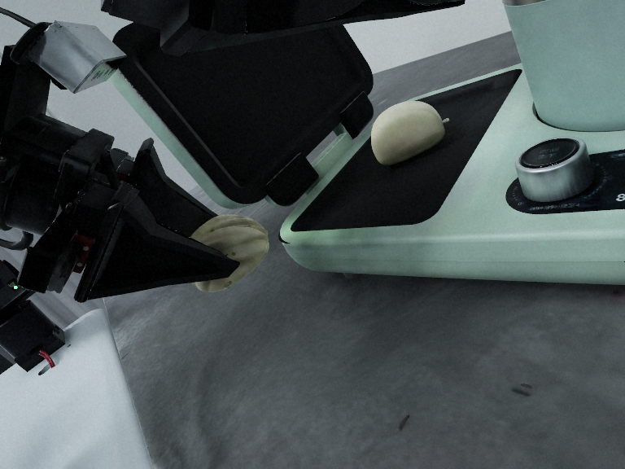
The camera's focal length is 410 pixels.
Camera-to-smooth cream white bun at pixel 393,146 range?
about 0.351 m
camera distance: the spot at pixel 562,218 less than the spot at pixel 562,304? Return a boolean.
true
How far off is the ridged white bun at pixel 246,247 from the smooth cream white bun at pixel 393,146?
about 0.172 m
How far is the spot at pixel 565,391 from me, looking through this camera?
about 0.189 m
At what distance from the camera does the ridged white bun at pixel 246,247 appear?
about 0.249 m
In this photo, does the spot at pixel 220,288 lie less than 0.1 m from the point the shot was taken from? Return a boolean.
false
